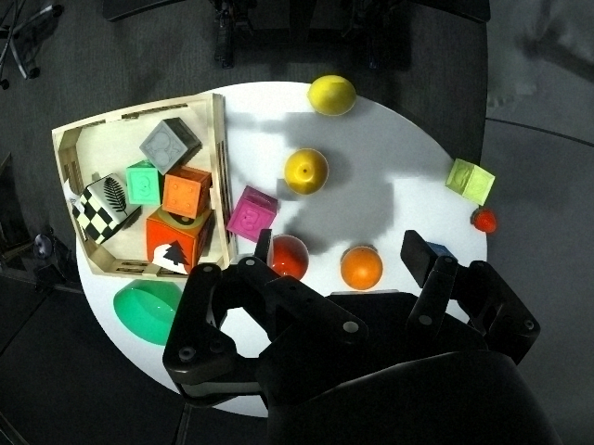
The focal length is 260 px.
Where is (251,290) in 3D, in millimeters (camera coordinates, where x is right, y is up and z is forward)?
(-21, -31, 113)

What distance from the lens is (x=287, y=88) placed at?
32.0 centimetres

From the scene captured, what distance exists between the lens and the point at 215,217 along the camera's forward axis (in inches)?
15.53

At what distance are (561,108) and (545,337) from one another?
88.5 centimetres

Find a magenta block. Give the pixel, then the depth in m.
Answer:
(250, 222), 0.347 m

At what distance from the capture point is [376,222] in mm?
412

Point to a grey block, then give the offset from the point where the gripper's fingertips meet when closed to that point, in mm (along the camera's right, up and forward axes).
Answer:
[163,142], offset (-199, 111, 117)

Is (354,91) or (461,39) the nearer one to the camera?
(354,91)

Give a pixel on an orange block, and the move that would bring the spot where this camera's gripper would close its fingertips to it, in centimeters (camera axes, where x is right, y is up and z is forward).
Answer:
[191,197], offset (-17.0, 4.2, 15.4)

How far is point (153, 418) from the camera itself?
0.739 m

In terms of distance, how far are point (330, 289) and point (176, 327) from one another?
1.377ft

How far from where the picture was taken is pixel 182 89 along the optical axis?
938mm

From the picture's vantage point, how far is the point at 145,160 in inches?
13.60

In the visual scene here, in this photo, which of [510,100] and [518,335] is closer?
[518,335]

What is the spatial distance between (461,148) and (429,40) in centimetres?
55.5

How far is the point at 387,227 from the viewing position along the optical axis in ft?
1.368

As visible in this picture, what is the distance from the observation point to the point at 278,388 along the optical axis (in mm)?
60

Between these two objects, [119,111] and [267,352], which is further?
[119,111]

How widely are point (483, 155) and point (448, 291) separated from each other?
1.378m

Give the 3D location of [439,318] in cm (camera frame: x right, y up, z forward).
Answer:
(4.8, -3.3, 7.4)

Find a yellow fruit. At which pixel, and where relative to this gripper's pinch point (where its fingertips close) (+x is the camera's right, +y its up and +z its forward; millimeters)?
(302, 171), offset (-21, 71, 145)

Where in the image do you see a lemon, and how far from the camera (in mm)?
[326, 95], 279 mm
